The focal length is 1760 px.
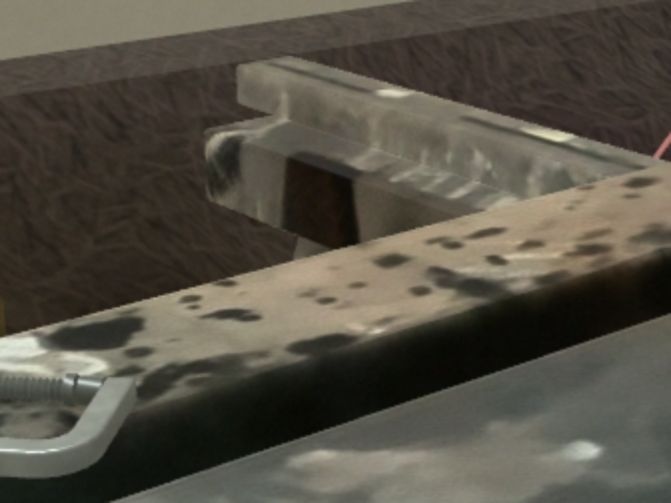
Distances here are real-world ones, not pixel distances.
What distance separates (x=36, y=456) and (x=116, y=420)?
0.108 feet

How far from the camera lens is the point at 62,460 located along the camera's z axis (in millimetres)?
464

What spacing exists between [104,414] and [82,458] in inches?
0.77

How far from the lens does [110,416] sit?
483 millimetres

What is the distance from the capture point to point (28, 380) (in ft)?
1.675

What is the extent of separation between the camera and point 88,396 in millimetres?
505

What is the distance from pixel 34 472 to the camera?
0.463m

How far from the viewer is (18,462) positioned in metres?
0.463

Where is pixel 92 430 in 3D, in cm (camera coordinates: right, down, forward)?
(-6.5, 4.8, 47.4)

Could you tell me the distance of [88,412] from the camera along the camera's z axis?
1.591 feet

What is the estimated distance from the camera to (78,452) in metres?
0.466

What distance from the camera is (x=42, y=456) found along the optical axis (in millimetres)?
462

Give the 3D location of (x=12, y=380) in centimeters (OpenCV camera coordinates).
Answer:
(-9.4, 3.7, 51.0)

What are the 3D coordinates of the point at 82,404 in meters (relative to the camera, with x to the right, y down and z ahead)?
(-0.073, 0.044, 0.507)

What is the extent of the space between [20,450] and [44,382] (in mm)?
48
